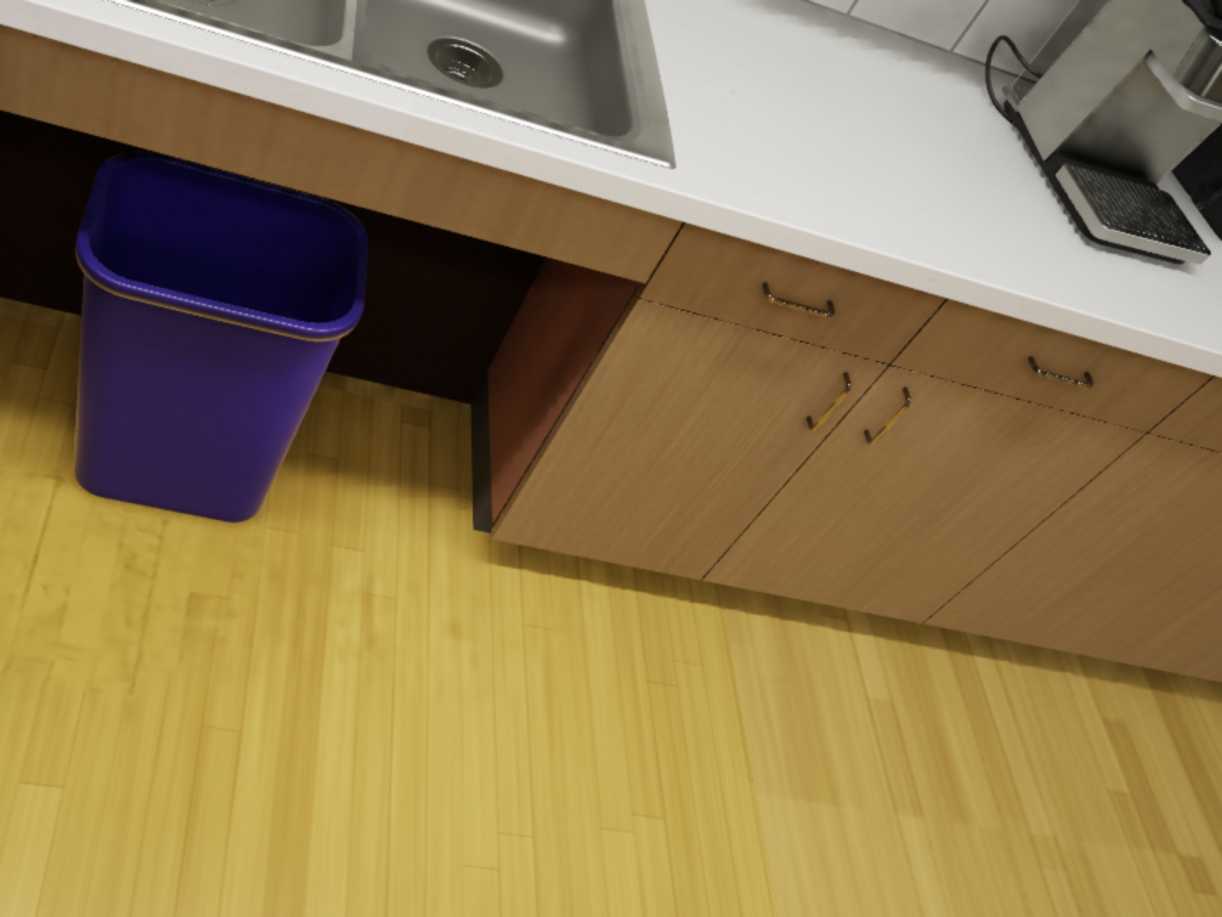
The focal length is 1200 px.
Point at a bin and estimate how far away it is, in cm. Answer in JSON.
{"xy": [179, 294], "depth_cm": 154.8}
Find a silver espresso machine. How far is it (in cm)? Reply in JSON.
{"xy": [1110, 119], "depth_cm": 176.8}
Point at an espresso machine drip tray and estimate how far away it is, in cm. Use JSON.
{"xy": [1102, 192], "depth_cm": 177.2}
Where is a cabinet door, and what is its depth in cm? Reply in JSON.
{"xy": [931, 452], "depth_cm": 188.8}
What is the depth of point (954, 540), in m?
2.075
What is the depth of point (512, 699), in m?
1.957
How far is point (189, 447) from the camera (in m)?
1.811
